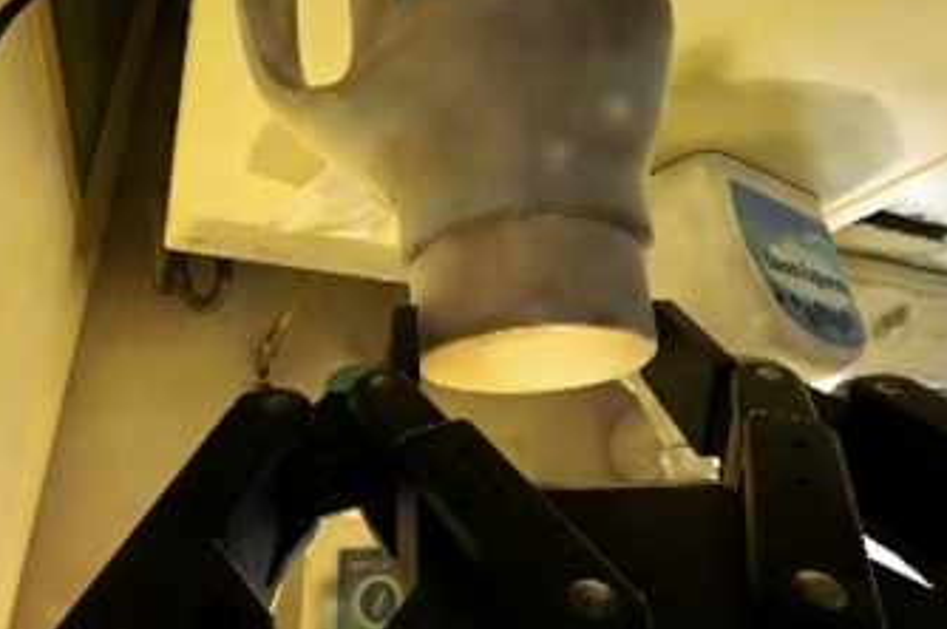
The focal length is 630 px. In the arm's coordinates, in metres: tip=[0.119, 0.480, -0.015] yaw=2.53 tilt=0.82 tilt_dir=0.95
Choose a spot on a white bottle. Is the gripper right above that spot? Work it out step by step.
White bottle: at (491, 15)
Going straight down, the gripper lands at: (522, 274)
Error right in the image ≈ -0.010 m
Error up in the image ≈ 0.041 m
Image right, in the arm's axes = (cos(yaw), sin(yaw)) = (cos(2.53), sin(2.53)) = (-0.819, 0.574)
Image up, in the arm's axes = (-sin(yaw), cos(yaw)) = (-0.574, -0.819)
Move = error right × image right + error up × image up = -0.010 × (-0.819, 0.574) + 0.041 × (-0.574, -0.819) = (-0.015, -0.039) m
Goal = tip + move = (0.119, 0.480) + (-0.015, -0.039) = (0.104, 0.441) m
Distance to move = √((-0.015)² + (-0.039)²) = 0.042 m
Lined up (within 0.02 m)? 0.042 ≥ 0.02, so no
